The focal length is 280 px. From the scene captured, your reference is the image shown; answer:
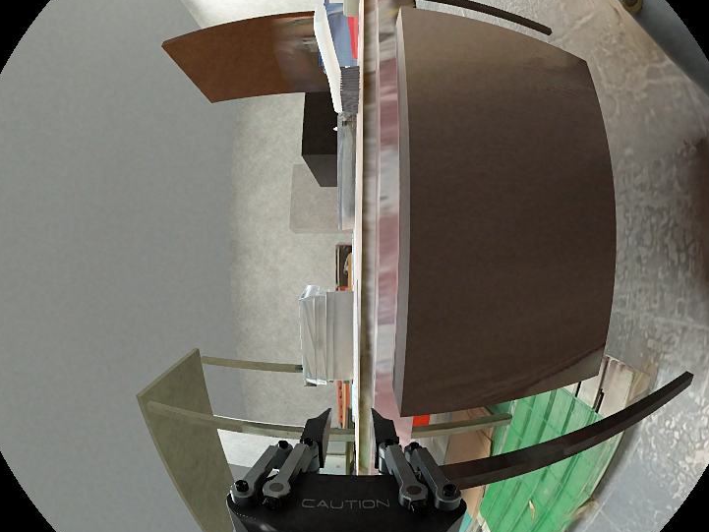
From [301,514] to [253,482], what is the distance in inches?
0.91

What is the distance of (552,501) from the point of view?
1.629 ft

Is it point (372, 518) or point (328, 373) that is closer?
point (372, 518)

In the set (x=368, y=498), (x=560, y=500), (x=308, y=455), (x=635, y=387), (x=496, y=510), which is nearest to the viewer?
(x=368, y=498)

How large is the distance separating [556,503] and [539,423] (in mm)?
305

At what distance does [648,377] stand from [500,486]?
0.801m

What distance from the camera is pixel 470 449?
1165 millimetres

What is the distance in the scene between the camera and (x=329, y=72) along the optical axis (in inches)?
9.72

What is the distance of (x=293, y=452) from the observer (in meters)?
0.106

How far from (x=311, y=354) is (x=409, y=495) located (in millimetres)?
478

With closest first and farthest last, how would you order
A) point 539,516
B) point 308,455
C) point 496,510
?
1. point 308,455
2. point 539,516
3. point 496,510

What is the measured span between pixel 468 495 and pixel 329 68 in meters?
1.781

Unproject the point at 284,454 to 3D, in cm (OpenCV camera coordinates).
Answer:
(-3.5, 9.3, 11.3)

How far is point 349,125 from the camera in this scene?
16.71 inches

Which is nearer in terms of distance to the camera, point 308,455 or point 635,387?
point 308,455

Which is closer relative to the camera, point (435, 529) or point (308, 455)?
point (435, 529)

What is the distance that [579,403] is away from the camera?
1.737 ft

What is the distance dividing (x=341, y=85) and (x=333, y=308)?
41.8cm

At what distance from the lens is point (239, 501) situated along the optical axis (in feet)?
0.232

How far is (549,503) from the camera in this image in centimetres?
50.4

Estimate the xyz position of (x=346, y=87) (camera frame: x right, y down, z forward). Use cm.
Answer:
(-1.0, -21.5, 28.8)

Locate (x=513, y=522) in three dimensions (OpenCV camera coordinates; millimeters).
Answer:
(623, 1018, 633)

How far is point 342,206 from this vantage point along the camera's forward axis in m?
0.478
